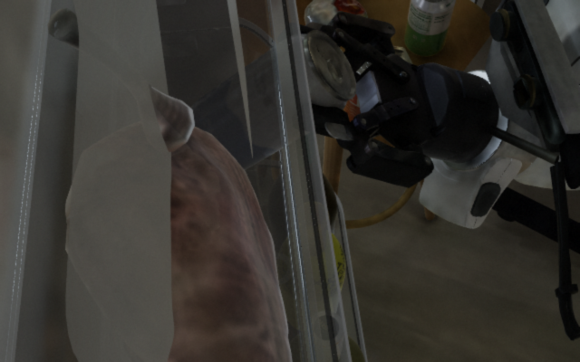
- Report the depth value at pixel column 180, row 267. Report lengths in m.
= 0.263
- Need depth of pixel column 341, row 256 from the camera. Report lengths in m.
= 0.624
- Could you check if pixel column 358, row 56 is closer to the camera than 0.79 meters?
= Yes
- For the log: distance between pixel column 362, row 102 and pixel column 393, row 277 (m)?
= 1.043
- How far from the camera would you say pixel column 362, row 102 is (m)?
= 0.483
